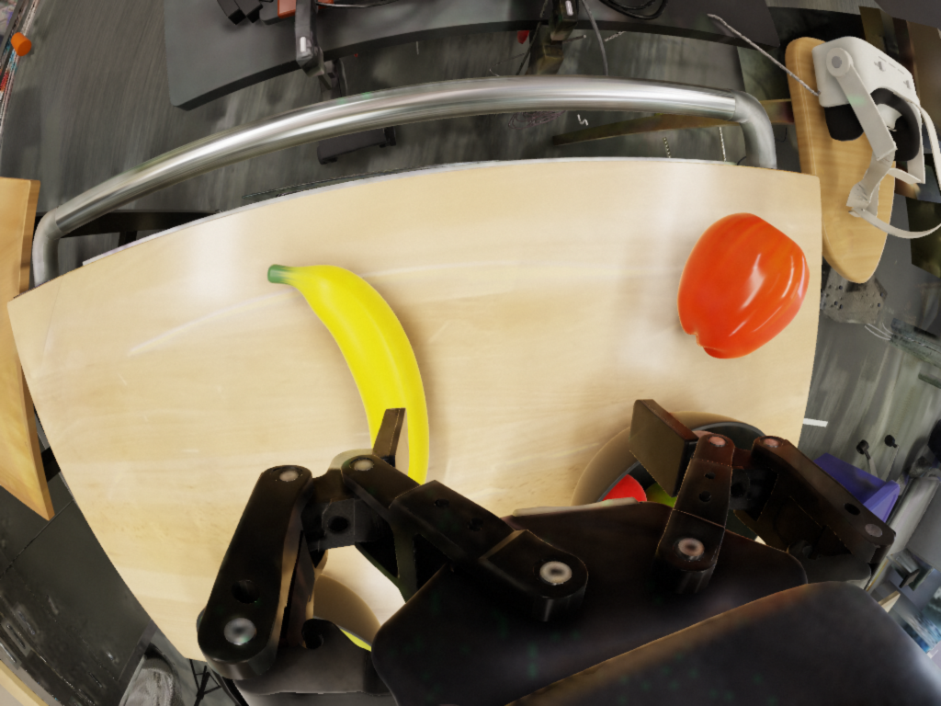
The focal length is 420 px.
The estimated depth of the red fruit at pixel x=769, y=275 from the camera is 175 millimetres.
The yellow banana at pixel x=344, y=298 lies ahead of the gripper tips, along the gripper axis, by 62 millimetres.
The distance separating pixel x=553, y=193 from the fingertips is 138 millimetres.
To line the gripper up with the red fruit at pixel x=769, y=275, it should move 140 millimetres right and 60 millimetres up.
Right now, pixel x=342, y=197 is 156 millimetres from the gripper tips.
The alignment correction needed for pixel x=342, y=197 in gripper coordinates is 84 millimetres left and 95 millimetres up.
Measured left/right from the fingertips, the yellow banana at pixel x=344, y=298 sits 78 millimetres left.
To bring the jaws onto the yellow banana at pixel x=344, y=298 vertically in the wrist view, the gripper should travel 40 millimetres up.
